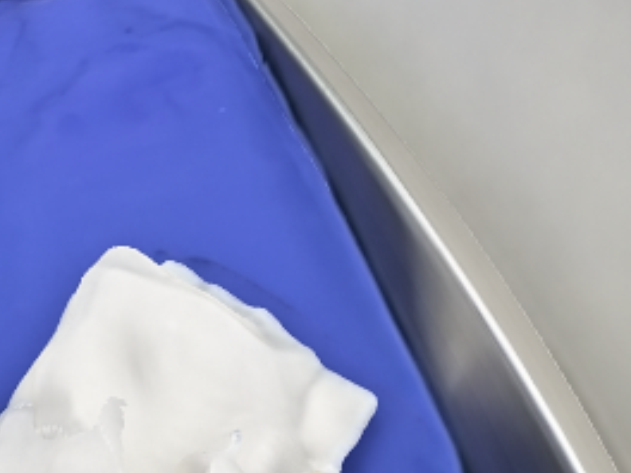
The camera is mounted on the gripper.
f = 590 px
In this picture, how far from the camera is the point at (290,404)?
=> I'd say 0.141 m.
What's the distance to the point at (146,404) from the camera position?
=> It's about 0.133 m away.
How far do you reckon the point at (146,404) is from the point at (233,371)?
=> Straight line: 0.022 m.
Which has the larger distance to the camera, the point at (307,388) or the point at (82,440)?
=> It's the point at (307,388).
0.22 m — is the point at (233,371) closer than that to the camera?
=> yes
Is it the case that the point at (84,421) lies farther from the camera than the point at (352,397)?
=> no
